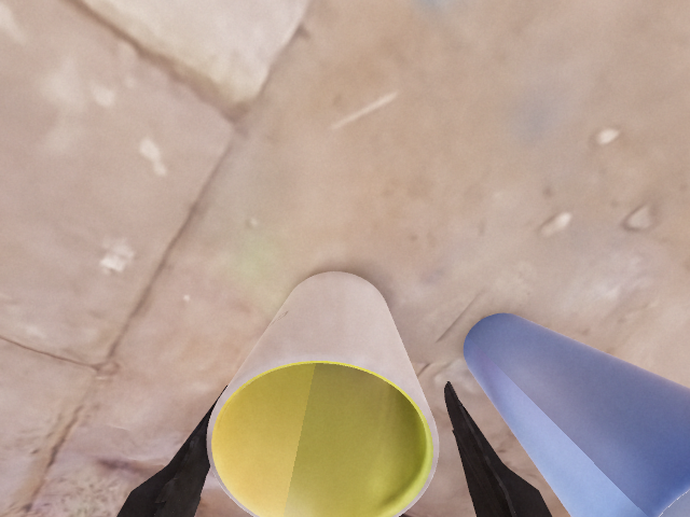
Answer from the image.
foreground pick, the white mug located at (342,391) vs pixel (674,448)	Pixel (674,448).
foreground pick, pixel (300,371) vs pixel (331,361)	Pixel (331,361).
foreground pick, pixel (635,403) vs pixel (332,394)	Pixel (635,403).
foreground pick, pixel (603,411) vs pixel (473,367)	Pixel (603,411).
